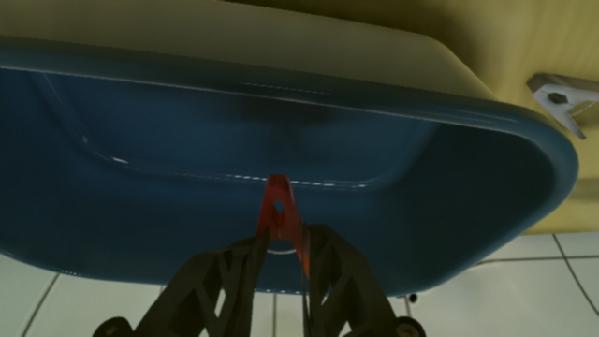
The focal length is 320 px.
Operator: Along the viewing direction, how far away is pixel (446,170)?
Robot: 0.168 m.
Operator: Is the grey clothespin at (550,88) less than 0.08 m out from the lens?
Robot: No.
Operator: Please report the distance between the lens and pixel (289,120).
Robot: Looks like 0.181 m.
